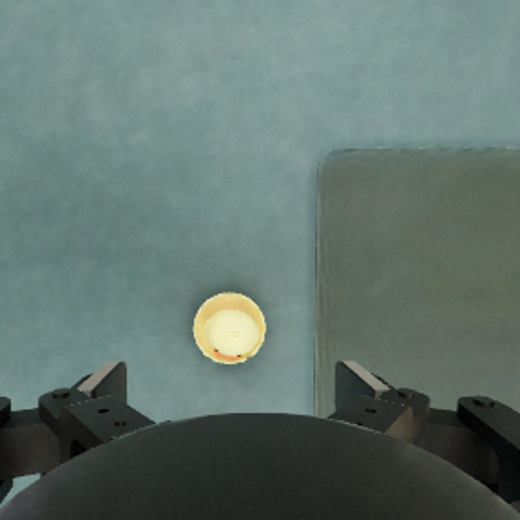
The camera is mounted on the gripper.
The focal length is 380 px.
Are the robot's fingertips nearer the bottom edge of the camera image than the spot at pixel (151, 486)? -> No.
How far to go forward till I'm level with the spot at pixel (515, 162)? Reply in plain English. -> Looks like 103 millimeters.
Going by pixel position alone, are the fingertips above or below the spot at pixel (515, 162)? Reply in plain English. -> The fingertips appear below the spot at pixel (515, 162) in the photo.
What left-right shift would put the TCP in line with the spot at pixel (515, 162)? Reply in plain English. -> From here, 193 millimeters right.
